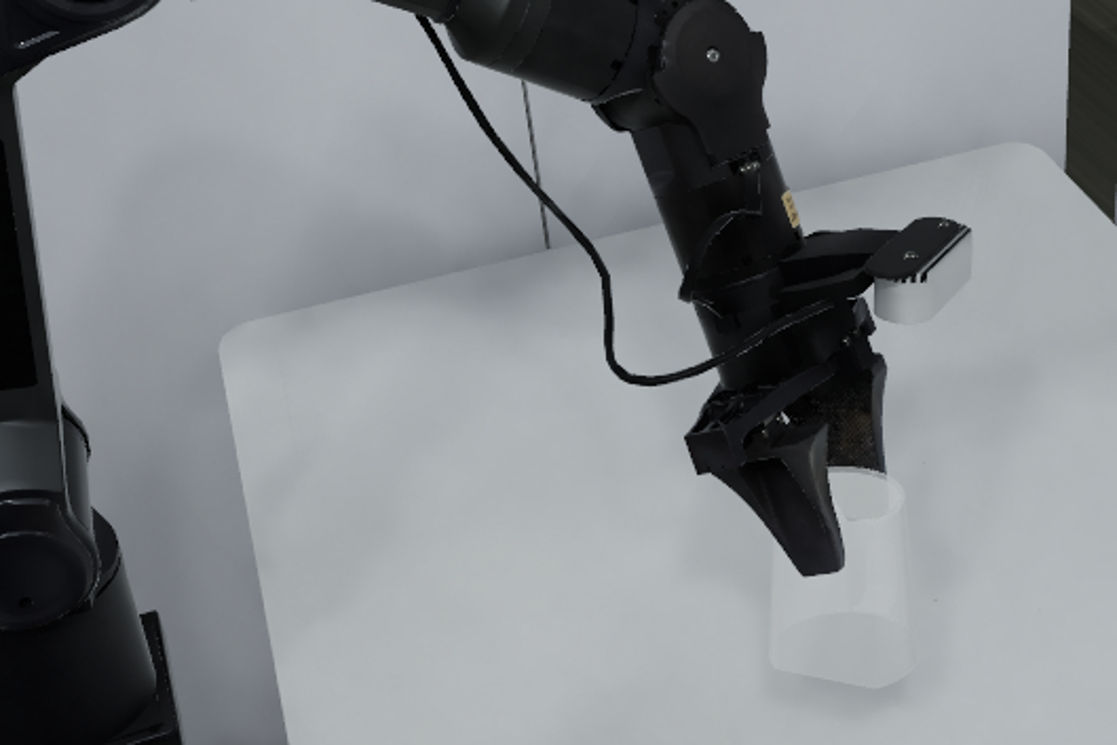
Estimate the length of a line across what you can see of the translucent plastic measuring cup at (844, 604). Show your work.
Physical size ~ 9.7 cm
Edge pixels: (844, 466), (844, 681)
Size in the image = 681 - 466 = 215 px
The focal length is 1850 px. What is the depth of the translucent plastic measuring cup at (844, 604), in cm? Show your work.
Depth = focal length * physical size / size in the image = 1850 * 9.7 / 215 = 83.5 cm
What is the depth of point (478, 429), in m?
1.132
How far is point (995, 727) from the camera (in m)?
0.914
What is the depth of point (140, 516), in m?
1.290
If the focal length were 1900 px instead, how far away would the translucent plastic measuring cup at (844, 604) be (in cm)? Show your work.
Depth = focal length * physical size / size in the image = 1900 * 9.7 / 215 = 85.7 cm
